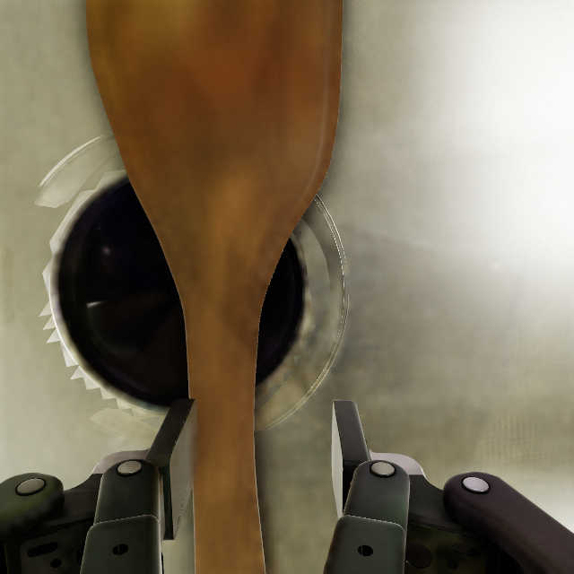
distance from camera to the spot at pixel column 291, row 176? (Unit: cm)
Roughly 15.9 centimeters

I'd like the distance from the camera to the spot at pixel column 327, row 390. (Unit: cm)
Roughly 18.3 centimeters

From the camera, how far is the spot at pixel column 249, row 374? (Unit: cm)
Roughly 16.9 centimeters

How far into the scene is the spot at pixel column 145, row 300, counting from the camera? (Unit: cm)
Roughly 19.4 centimeters

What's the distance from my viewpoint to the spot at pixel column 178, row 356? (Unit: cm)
Roughly 19.5 centimeters

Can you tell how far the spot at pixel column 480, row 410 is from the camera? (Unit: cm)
Roughly 18.4 centimeters

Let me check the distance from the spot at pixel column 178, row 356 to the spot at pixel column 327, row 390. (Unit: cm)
Roughly 5.9 centimeters

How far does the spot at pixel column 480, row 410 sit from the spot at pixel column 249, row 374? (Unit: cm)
Roughly 8.6 centimeters

